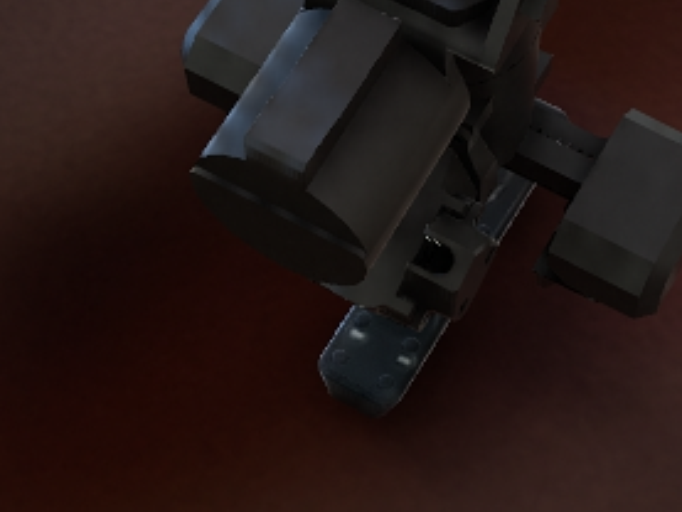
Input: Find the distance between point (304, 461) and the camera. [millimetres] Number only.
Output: 752
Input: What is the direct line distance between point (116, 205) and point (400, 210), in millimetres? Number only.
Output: 327
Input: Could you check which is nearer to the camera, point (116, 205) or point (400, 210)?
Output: point (400, 210)
